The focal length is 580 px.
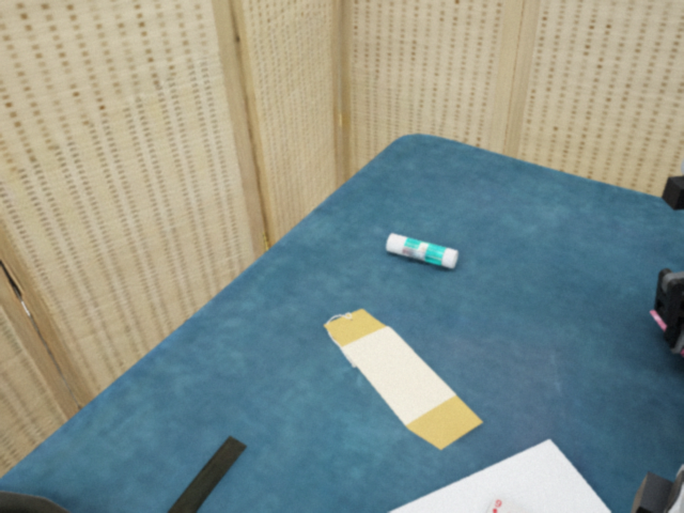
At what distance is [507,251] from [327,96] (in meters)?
0.90

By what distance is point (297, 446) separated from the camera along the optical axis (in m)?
0.59

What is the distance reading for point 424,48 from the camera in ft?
4.72

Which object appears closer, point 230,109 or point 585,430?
point 585,430

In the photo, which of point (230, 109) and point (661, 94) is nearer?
point (230, 109)

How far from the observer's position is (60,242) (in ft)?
3.53

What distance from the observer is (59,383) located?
1.24 metres

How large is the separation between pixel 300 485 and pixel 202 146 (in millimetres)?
750

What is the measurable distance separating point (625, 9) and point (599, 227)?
1.888 ft

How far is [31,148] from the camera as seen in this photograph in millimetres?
959

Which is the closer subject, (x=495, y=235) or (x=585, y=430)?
(x=585, y=430)

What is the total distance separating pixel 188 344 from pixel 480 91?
103.0 centimetres

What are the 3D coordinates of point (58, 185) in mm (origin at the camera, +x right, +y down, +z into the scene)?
(-497, -124, 1017)

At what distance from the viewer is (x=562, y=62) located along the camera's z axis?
1286mm

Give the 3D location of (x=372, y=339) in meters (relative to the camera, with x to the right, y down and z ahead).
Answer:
(0.037, 0.100, 0.701)

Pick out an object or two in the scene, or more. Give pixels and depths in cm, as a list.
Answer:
- tan strip [412, 389]: 63.9 cm

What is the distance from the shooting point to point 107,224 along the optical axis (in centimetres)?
110.9

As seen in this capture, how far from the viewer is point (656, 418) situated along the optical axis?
604 mm
